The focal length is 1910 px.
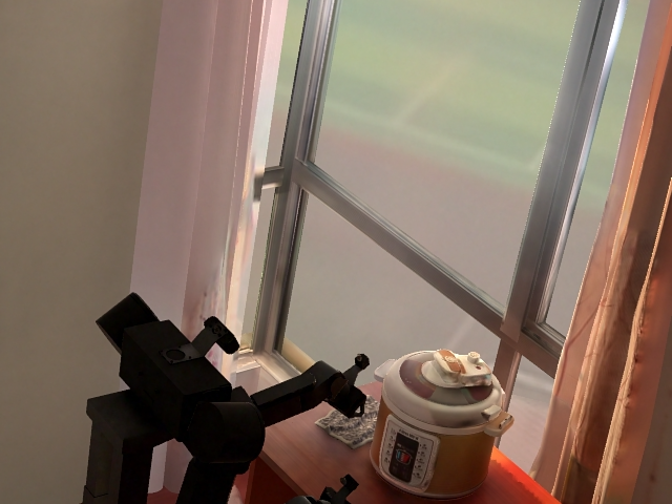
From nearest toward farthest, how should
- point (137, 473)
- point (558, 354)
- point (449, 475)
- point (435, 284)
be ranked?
point (137, 473)
point (449, 475)
point (558, 354)
point (435, 284)

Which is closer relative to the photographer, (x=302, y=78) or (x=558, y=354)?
(x=558, y=354)

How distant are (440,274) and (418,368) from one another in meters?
0.60

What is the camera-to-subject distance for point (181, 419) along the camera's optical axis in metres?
3.83

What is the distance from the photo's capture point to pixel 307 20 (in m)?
5.08

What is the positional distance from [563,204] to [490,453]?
0.61 m

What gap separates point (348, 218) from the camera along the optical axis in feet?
16.89

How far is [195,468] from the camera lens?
149.61 inches

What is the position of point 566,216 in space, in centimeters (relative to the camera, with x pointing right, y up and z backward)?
(54.3, 8.3, -450.8)

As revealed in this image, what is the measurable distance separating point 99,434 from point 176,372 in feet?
0.76

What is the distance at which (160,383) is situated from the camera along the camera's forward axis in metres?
3.87

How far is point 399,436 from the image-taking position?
13.952 ft

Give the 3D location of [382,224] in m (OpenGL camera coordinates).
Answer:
(0.123, 0.073, -5.035)

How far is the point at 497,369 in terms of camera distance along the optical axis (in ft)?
15.66

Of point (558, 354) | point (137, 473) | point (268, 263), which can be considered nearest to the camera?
point (137, 473)

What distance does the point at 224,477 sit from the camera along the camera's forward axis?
12.469 feet

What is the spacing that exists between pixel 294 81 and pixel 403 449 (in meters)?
1.30

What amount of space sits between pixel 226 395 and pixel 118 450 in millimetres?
246

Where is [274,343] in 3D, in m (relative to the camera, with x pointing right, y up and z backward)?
(-0.178, -0.266, -5.545)

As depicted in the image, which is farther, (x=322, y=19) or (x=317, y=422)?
(x=322, y=19)

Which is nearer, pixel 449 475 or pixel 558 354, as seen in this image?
pixel 449 475

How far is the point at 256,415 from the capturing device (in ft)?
12.47

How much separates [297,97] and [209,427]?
1.61 m
